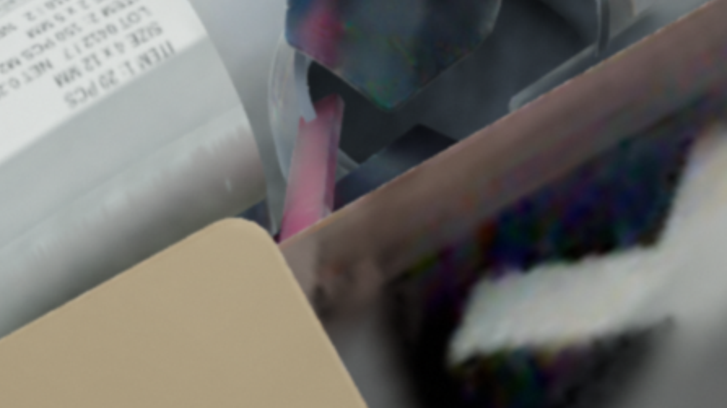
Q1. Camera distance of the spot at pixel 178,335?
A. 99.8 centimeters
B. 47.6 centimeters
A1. B. 47.6 centimeters

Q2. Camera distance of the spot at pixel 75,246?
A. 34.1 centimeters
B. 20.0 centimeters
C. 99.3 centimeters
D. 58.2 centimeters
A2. D. 58.2 centimeters

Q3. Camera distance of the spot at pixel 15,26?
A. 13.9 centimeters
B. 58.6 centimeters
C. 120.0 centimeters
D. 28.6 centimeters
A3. B. 58.6 centimeters

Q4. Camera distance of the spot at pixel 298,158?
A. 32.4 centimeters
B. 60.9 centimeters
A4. B. 60.9 centimeters

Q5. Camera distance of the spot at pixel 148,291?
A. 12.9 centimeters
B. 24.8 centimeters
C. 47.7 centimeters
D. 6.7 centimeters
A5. C. 47.7 centimeters

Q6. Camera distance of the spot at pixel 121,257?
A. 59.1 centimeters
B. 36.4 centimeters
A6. A. 59.1 centimeters

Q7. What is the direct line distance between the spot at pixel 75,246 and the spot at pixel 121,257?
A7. 1.2 centimeters

